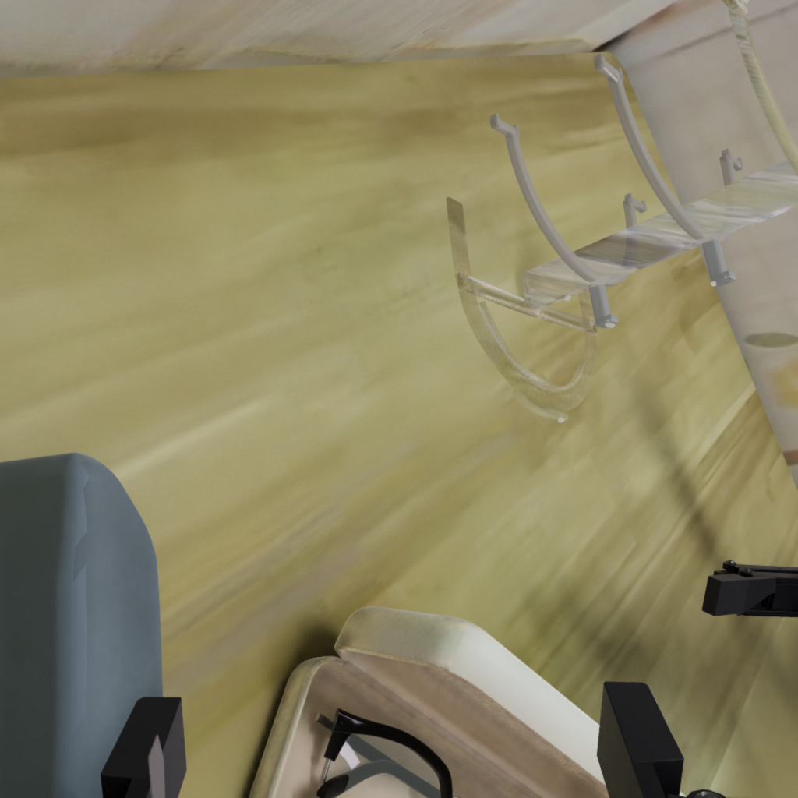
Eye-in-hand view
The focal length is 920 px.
In the wrist view, how should the gripper be shifted to sit in line with the clear display rack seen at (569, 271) (cm)? Roughly is fine.
About 9 centimetres right and 1 centimetre up.
In the wrist view, how should the gripper be shifted to sit in line with point (38, 553) (cm)? Roughly is fine.
About 7 centimetres left and 1 centimetre up.
In the wrist view, how should the gripper be shifted to sit in line with point (89, 395) (cm)? Roughly is fine.
About 10 centimetres left and 1 centimetre up.
lateral delta fingertips to point (746, 594)
I need it in cm. Roughly is fine.
15 centimetres right, roughly.
please estimate depth for the clear display rack
I need it in cm. Roughly is fine.
Close to 50 centimetres.
